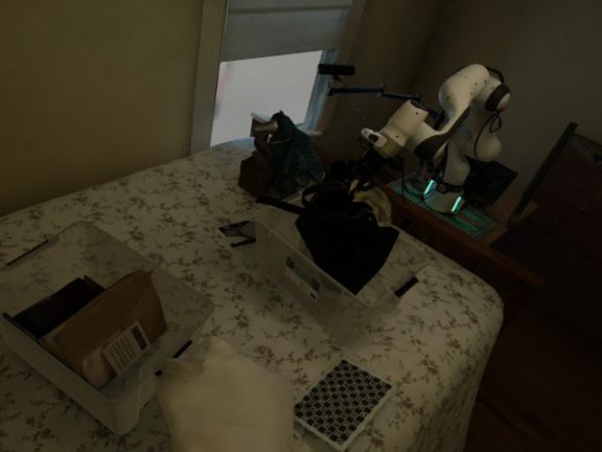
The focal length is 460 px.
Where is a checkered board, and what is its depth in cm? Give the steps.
Position in the image: (333, 391)
Edges: (318, 379), (368, 422)
Span in the image = √((368 - 318)² + (422 - 379)²) = 66 px
Real span ≈ 20.0 cm
Depth = focal length · real span / span in the image = 460 · 20.0 / 66 = 139.4 cm
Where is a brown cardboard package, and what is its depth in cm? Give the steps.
Position in the image: (134, 317)
Edges: (76, 371), (147, 272)
Span in the image = √((147 - 76)² + (371 - 272)²) = 122 px
Real span ≈ 31.1 cm
Depth = focal length · real span / span in the image = 460 · 31.1 / 122 = 117.3 cm
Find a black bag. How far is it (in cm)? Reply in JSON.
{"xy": [329, 238], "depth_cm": 152.9}
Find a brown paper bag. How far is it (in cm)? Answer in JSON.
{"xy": [251, 168], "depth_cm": 206.9}
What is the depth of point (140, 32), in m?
1.88
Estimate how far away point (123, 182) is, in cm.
208.2
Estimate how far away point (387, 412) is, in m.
1.37
